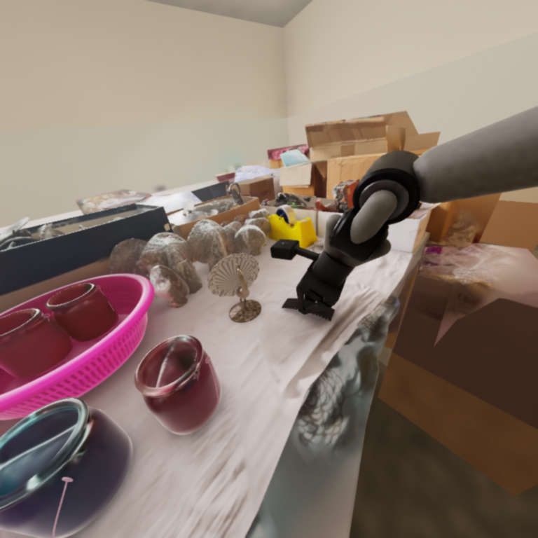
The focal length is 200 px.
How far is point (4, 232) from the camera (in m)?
0.479
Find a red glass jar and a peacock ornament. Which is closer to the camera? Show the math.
Red glass jar: pixel (194, 390), depth ≈ 21.9 cm
Peacock ornament: pixel (237, 273), depth ≈ 40.4 cm
Comparison: 21.9 < 40.4
Closer to the camera: red glass jar
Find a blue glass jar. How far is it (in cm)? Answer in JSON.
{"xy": [81, 459], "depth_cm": 17.5}
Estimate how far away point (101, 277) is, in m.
0.456
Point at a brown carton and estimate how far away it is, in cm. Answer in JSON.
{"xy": [469, 348], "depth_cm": 53.9}
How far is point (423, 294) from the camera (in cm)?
56.7
